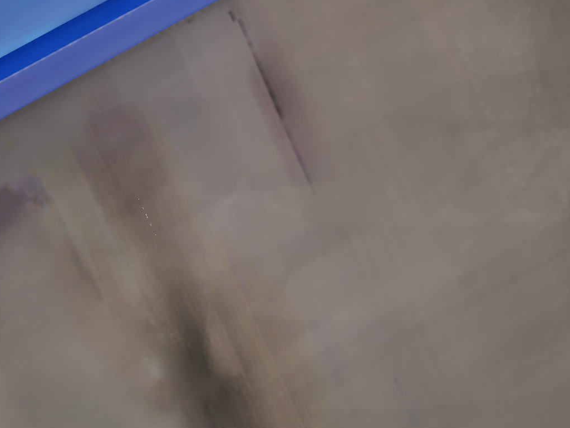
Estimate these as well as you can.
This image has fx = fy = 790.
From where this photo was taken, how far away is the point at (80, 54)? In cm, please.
It's 63.1 cm away.
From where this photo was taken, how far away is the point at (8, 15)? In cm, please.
It's 38.1 cm away.
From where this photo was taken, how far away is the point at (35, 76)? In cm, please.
It's 60.7 cm away.
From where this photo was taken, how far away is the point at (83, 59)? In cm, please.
It's 66.7 cm away.
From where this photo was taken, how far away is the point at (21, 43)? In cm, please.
It's 46.1 cm away.
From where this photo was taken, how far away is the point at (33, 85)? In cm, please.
It's 64.8 cm away.
